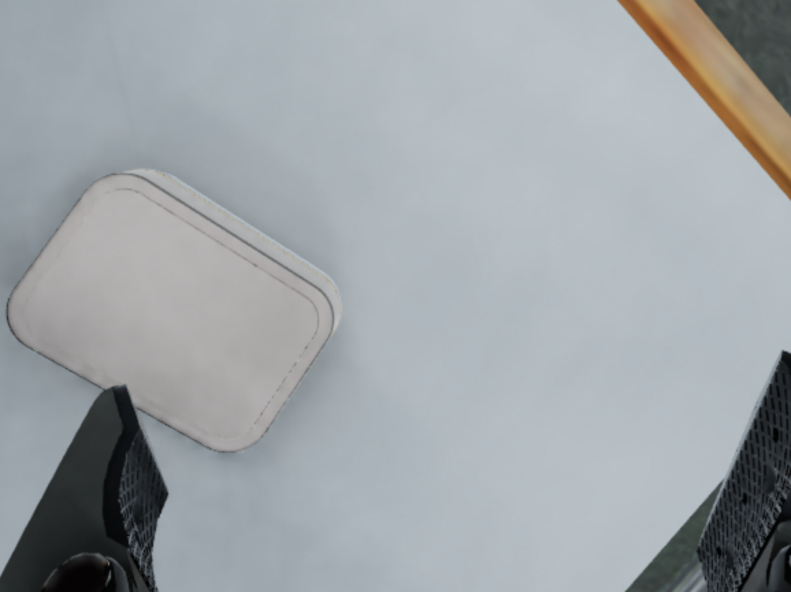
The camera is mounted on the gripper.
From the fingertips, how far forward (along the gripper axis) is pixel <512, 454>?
120mm

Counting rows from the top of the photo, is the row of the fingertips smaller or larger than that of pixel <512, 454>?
smaller

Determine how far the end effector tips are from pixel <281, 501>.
251mm

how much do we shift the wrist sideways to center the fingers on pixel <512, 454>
38mm right

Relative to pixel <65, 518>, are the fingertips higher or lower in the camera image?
higher

